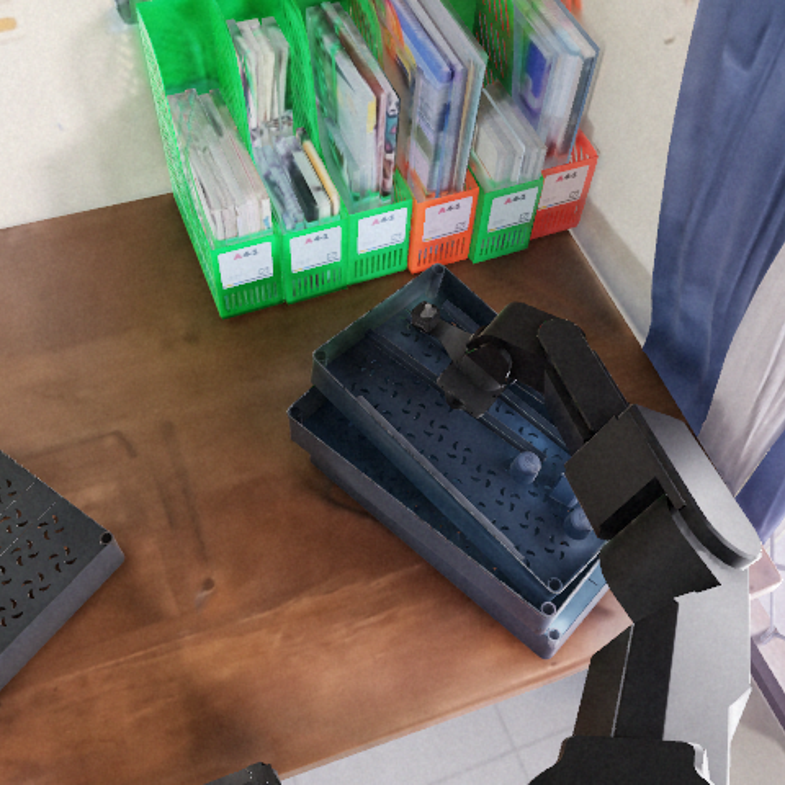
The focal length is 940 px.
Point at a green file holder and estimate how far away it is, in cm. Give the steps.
Pixel: (332, 237)
Opposite edges: (281, 256), (348, 245)
Span in the image = sqrt((348 - 281)**2 + (256 - 245)**2) = 68 px
Real span ~ 9.7 cm
Distance = focal length * real span / span in the image = 940 * 9.7 / 68 = 134.1 cm
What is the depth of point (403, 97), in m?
1.264
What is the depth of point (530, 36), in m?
1.287
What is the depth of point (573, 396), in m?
0.903
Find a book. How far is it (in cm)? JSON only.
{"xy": [378, 100], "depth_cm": 120.1}
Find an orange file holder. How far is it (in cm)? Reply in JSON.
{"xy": [448, 219], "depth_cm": 134.9}
